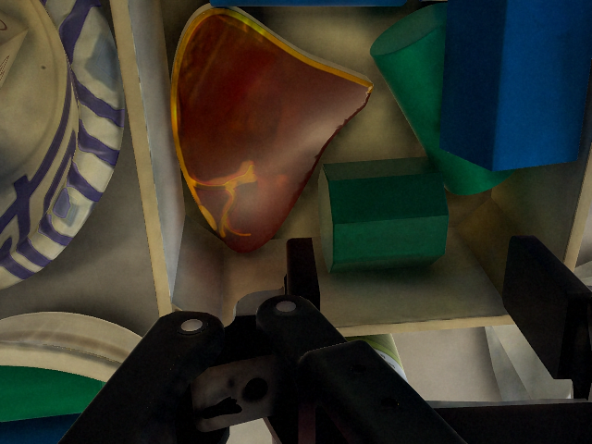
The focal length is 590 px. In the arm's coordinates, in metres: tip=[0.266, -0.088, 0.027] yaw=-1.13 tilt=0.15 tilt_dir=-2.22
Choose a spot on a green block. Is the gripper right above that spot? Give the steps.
Green block: pixel (411, 218)
Spot straight below the gripper: (384, 210)
Error right in the picture: about 0.009 m
Error up in the picture: about -0.002 m
Picture right, in the arm's axes = (cos(yaw), sin(yaw)) = (cos(-1.13), sin(-1.13)) = (0.427, -0.904)
Picture up, in the arm's axes = (-sin(yaw), cos(yaw)) = (0.904, 0.427)
Move = error right * picture right + error up * picture up = 0.009 * (0.427, -0.904) + (-0.002) * (0.904, 0.427) = (0.002, -0.009) m
New position = tip + move = (0.266, -0.088) + (0.002, -0.009) = (0.268, -0.097) m
Distance to move = sqrt(0.002^2 + (-0.009)^2) = 0.009 m
Lined up (within 0.02 m)? 0.009 < 0.02, so yes
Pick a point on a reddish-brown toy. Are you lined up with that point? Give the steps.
Reddish-brown toy: pixel (243, 92)
Spot straight below the gripper: (384, 210)
Error right in the picture: about -0.044 m
Error up in the picture: about 0.035 m
Picture right, in the arm's axes = (cos(yaw), sin(yaw)) = (cos(-1.13), sin(-1.13)) = (0.427, -0.904)
Picture up, in the arm's axes = (-sin(yaw), cos(yaw)) = (0.904, 0.427)
Move = error right * picture right + error up * picture up = -0.044 * (0.427, -0.904) + 0.035 * (0.904, 0.427) = (0.013, 0.055) m
New position = tip + move = (0.266, -0.088) + (0.013, 0.055) = (0.279, -0.033) m
Distance to move = sqrt(0.013^2 + 0.055^2) = 0.057 m
Lined up (within 0.02 m)? 0.057 >= 0.02, so no
